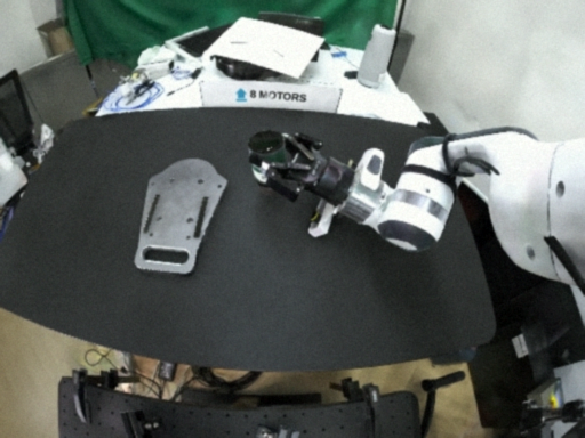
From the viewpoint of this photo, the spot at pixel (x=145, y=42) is 117.4 cm away.
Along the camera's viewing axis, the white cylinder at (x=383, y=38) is 75.3 cm out.
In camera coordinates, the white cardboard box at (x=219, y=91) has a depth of 69.8 cm.
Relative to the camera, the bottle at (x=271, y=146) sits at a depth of 41.7 cm.
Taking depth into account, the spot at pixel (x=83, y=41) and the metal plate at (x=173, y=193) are 169.1 cm apart.
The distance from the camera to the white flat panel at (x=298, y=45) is 65.7 cm.
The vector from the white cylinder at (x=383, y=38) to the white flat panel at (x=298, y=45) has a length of 35.7 cm.
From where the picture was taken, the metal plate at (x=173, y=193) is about 51.8 cm away.
